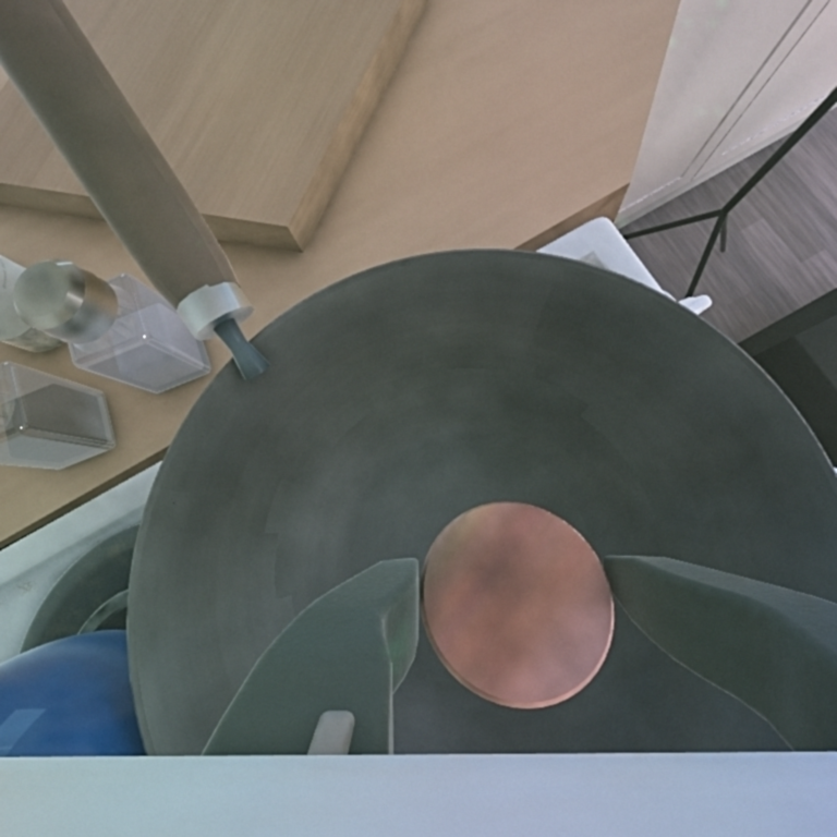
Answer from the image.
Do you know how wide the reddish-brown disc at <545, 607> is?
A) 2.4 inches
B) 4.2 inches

A

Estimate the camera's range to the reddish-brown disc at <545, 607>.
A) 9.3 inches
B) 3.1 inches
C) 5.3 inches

C

